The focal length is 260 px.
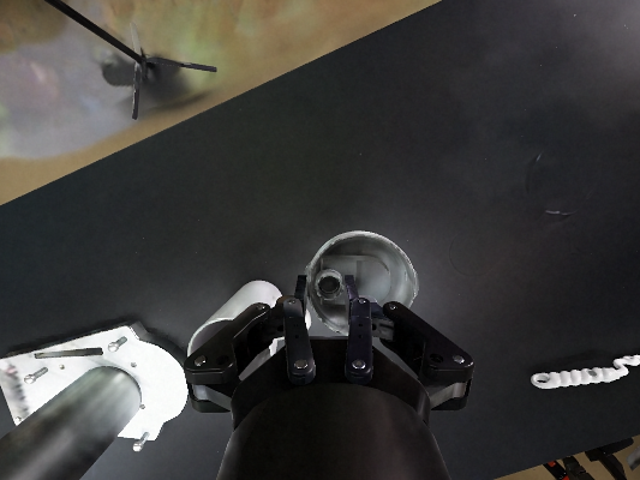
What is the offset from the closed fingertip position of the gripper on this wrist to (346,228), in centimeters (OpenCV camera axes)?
(3.2, -5.4, 14.7)

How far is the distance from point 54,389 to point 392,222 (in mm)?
548

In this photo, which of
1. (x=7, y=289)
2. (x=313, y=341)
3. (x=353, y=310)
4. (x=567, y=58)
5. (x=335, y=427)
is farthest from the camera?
(x=7, y=289)

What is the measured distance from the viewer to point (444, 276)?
1.224 feet

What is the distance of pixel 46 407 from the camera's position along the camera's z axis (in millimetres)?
309

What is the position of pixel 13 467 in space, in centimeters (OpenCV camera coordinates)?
(-28.6, 21.3, 24.9)

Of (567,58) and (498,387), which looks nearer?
(567,58)

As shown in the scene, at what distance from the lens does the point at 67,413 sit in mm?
305

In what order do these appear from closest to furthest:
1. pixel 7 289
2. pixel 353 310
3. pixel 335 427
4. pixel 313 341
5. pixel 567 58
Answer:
pixel 335 427, pixel 313 341, pixel 353 310, pixel 567 58, pixel 7 289

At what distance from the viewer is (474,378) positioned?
1.315 ft

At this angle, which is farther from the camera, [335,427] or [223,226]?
[223,226]

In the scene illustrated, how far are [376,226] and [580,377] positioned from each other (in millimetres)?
352

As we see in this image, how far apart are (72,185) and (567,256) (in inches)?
26.93

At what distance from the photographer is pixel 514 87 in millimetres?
328

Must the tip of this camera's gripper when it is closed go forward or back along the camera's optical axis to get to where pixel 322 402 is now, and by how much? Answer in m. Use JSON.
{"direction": "back", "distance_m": 0.140}

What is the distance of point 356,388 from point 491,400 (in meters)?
0.460

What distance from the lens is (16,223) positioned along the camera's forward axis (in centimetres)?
37.1

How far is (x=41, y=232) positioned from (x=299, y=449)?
1.627ft

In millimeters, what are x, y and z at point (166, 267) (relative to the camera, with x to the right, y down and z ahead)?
(-218, 38, 378)

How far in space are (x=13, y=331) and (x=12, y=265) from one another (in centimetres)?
10.5

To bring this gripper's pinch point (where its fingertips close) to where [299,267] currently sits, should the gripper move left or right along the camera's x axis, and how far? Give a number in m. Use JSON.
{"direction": "left", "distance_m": 0.033}

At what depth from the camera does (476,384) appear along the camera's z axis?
403 mm

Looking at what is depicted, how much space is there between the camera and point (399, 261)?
0.720 feet

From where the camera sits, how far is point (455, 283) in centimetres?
37.5

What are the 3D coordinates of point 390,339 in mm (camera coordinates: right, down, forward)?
(44, 61, 164)

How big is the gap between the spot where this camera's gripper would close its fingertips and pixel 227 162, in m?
0.232

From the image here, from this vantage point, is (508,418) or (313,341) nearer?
(313,341)
